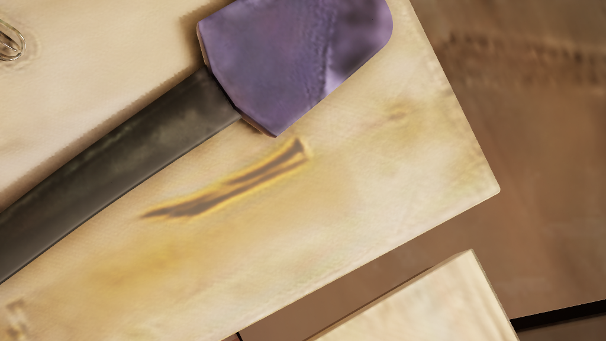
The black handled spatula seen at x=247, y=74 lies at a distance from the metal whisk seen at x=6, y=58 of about 119 millimeters.
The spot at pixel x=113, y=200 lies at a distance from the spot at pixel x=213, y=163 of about 61 millimeters.
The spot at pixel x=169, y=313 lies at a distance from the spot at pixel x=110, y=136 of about 88 millimeters.
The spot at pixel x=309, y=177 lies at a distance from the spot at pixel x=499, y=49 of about 398 millimeters.
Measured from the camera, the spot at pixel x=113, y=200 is 813 millimeters away.
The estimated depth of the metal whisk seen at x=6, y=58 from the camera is 808 millimeters.
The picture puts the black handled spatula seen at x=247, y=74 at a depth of 854 millimeters.
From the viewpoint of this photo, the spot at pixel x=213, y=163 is 851 millimeters away.
